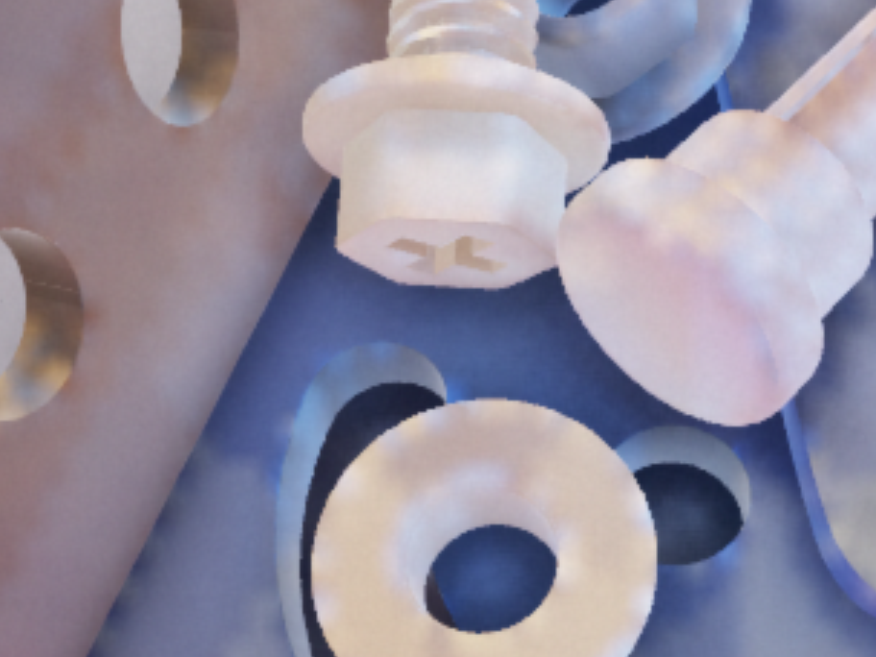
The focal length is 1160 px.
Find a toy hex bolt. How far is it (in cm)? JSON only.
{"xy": [430, 188], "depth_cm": 11.1}
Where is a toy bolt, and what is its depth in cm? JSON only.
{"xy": [693, 280], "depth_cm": 9.7}
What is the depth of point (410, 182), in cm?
11.1
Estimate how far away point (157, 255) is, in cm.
11.9
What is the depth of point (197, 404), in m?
0.13
